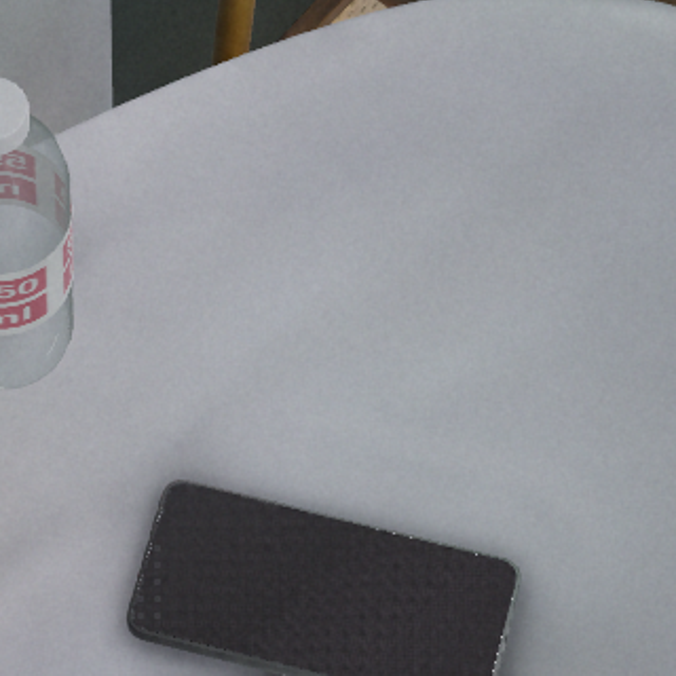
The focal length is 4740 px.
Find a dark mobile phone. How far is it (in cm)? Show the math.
Location: (290, 620)
Edges: (143, 555), (504, 643)
Size in pixels = √((504 − 143)² + (643 − 555)²) = 372 px
Actual size ≈ 15.9 cm
Depth = focal length × actual size ÷ size in pixels = 4740 × 15.9 ÷ 372 = 202.6 cm
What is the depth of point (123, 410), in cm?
209.1
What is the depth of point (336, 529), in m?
2.054
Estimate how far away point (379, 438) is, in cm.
208.4
